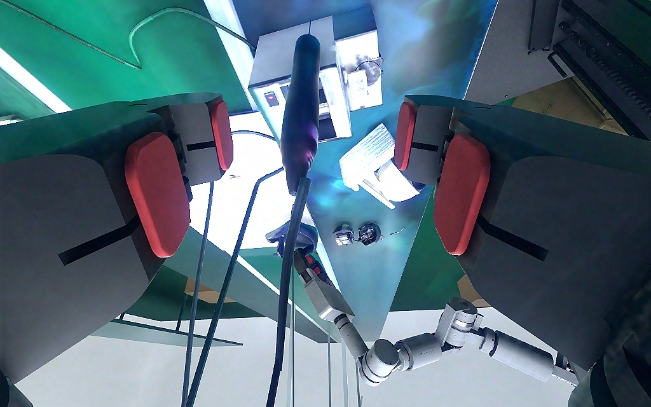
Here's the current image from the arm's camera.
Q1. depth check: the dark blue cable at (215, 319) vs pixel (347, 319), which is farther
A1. pixel (347, 319)

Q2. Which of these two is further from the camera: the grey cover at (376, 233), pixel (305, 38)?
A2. the grey cover at (376, 233)

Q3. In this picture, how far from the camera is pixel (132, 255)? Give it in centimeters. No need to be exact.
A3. approximately 6 cm

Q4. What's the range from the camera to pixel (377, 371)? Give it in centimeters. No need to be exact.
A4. approximately 63 cm

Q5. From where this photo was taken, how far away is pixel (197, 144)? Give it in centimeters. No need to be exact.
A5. approximately 13 cm

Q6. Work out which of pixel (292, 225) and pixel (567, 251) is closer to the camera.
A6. pixel (567, 251)

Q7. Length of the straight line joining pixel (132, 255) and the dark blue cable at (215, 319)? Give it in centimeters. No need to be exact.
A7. approximately 23 cm

